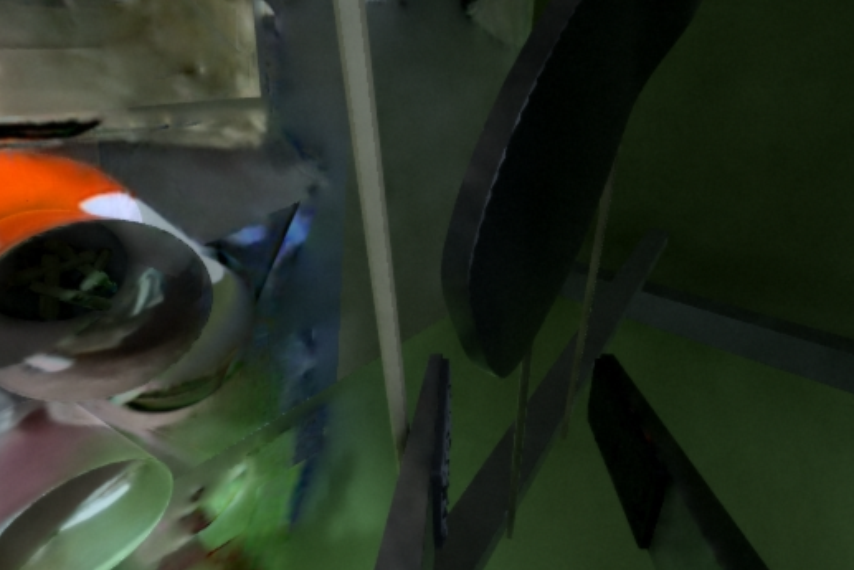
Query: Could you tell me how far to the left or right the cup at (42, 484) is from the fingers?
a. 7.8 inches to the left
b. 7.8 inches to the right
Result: a
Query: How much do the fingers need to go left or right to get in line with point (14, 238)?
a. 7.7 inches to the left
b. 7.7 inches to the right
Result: a
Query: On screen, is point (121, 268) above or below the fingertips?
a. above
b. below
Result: a
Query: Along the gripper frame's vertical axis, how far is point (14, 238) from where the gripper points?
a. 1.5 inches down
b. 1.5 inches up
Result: b
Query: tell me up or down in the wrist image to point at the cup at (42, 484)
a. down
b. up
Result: a
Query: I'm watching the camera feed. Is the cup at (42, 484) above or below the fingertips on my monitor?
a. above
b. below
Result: b
